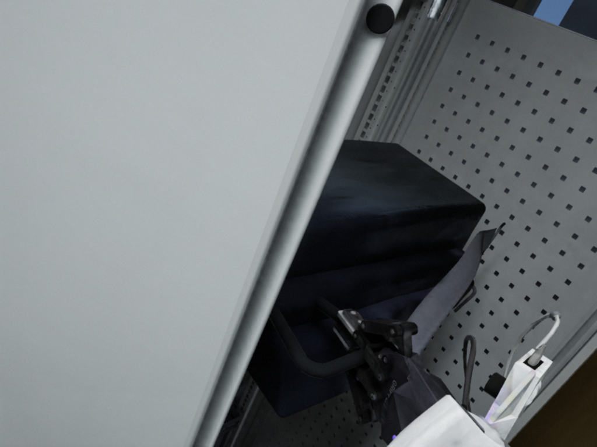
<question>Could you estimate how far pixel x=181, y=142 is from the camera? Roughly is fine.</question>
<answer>Roughly 28 cm.</answer>
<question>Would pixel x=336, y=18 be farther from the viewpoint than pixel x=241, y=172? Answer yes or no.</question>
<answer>No.</answer>
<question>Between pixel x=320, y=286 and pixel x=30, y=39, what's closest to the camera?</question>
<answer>Pixel x=30, y=39.</answer>
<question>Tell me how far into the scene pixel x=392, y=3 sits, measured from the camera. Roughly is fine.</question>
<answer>Roughly 25 cm.</answer>
